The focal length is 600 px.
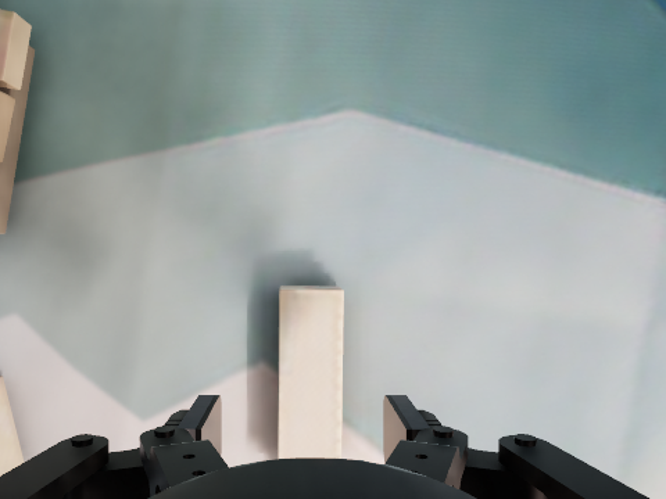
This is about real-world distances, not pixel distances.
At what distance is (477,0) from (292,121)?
90mm

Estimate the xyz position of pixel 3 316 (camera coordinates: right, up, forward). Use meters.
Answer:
(-0.134, -0.027, 0.235)

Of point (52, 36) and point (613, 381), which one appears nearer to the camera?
point (52, 36)

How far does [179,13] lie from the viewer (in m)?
0.237

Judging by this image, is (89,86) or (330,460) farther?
(89,86)

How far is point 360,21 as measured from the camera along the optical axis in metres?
0.243

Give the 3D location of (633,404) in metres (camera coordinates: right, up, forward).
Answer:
(0.124, -0.064, 0.255)

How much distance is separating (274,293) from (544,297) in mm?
111

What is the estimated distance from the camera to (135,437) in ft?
0.787

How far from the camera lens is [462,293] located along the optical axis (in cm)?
24.9

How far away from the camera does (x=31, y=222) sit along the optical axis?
0.235m

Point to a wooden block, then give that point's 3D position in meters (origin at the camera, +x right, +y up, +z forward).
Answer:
[299, 337], at (-0.013, -0.034, 0.228)

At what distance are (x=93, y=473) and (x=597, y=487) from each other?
0.349 feet

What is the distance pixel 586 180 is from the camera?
0.825 ft

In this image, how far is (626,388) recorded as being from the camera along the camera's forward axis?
25.5 centimetres

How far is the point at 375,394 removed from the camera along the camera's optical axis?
0.247 metres

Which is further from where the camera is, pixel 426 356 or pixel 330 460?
pixel 426 356

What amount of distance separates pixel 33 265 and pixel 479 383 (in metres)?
0.188
